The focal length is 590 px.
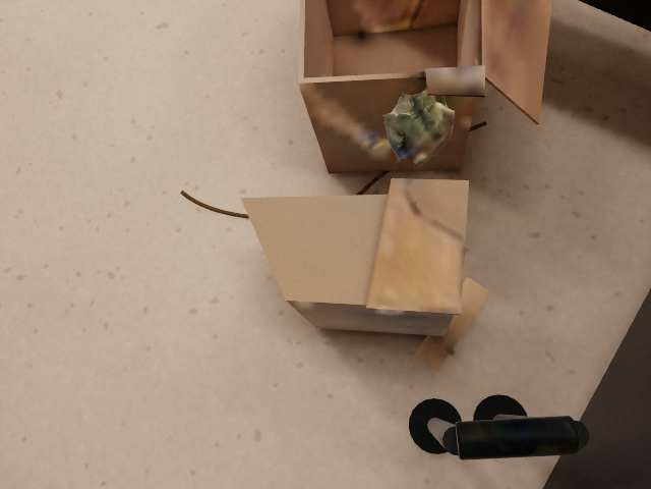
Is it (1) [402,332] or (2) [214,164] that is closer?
(1) [402,332]

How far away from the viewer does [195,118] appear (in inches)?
42.83

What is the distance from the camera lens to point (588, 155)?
3.188 feet

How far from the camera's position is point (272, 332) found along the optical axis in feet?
3.165

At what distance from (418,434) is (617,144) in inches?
22.37

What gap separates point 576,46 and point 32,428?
1122mm

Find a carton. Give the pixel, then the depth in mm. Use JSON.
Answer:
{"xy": [392, 290], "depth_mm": 693}

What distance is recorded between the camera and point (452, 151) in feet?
3.029

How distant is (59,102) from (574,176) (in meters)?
0.946

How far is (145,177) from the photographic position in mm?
1070

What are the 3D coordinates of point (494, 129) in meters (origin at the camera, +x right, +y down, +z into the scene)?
(0.287, -0.194, 1.005)

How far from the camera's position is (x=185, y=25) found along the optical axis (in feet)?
3.755

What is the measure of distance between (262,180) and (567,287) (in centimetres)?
53.0

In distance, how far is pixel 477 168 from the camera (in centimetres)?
99.1

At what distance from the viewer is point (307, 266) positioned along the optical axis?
725 millimetres

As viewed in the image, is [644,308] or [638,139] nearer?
[644,308]

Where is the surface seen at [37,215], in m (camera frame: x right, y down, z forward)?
(-0.525, -0.053, 1.079)
